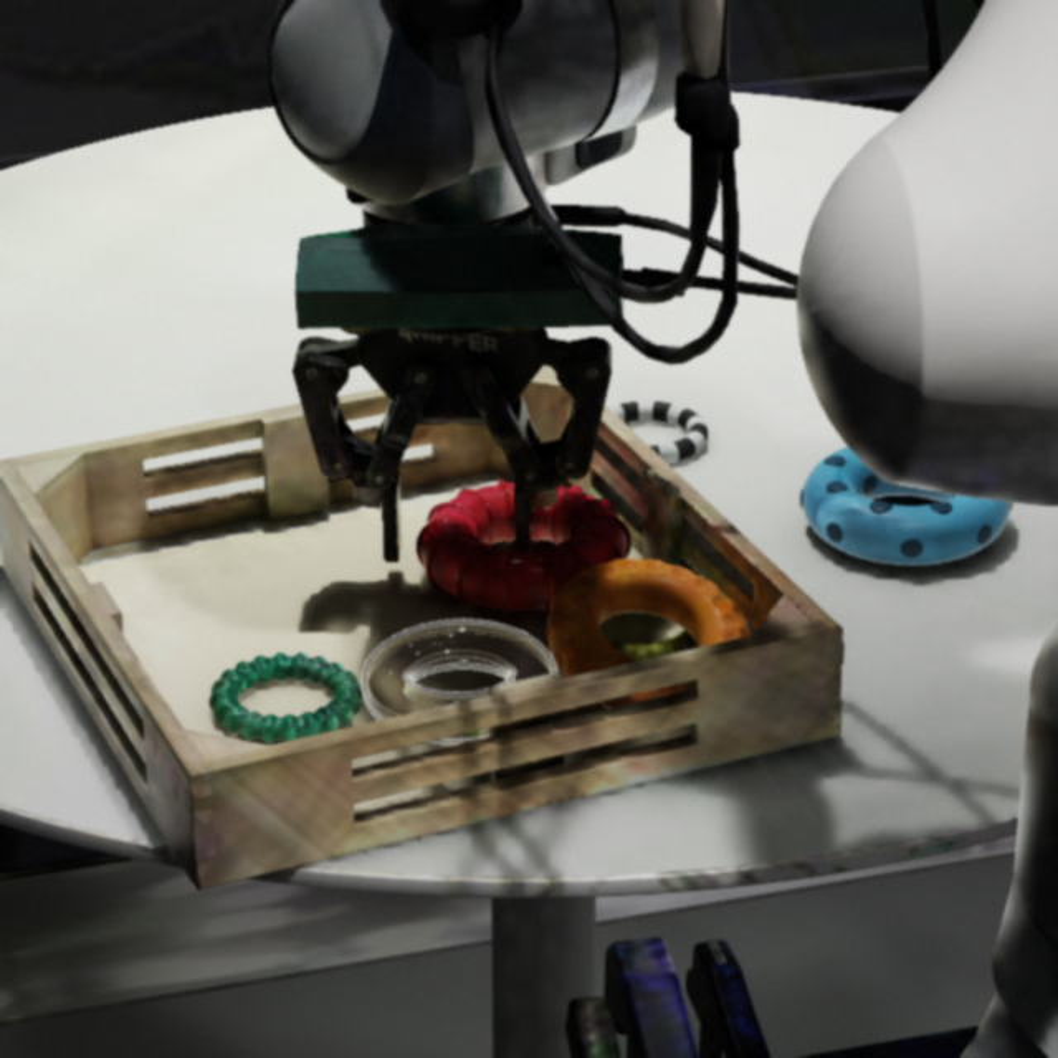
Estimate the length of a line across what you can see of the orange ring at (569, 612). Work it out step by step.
Actual size ≈ 8.1 cm
Edges: (547, 628), (720, 589)
Size in pixels = √((720 − 547)² + (628 − 589)²) = 177 px
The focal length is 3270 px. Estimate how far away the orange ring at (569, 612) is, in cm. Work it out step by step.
Depth = focal length × actual size / size in pixels = 3270 × 8.1 / 177 = 149.6 cm
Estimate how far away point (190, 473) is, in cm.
153.9
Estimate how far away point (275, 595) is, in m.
1.49
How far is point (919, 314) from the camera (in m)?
0.83
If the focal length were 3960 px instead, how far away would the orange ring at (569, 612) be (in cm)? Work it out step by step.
Depth = focal length × actual size / size in pixels = 3960 × 8.1 / 177 = 181.2 cm
